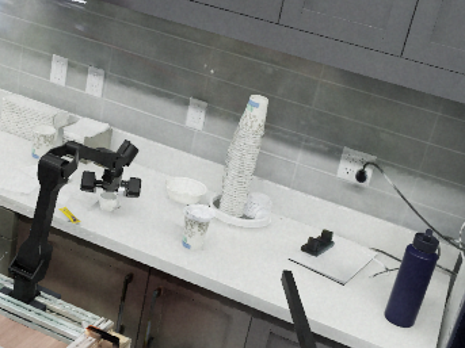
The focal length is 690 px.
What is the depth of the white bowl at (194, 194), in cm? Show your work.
True size ≈ 15.3 cm
Opposite edges: (166, 190), (207, 190)
Size in the image = 207 - 166 = 41 px
Depth = focal length * true size / size in the image = 690 * 15.3 / 41 = 257.5 cm
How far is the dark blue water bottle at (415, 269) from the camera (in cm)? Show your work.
True size ≈ 29.9 cm
Opposite edges: (396, 326), (430, 228)
Size in the image = sqrt((430 - 396)^2 + (326 - 228)^2) = 104 px
Depth = focal length * true size / size in the image = 690 * 29.9 / 104 = 198.4 cm
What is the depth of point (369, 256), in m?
2.328
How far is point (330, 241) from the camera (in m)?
2.323
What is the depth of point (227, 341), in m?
2.058
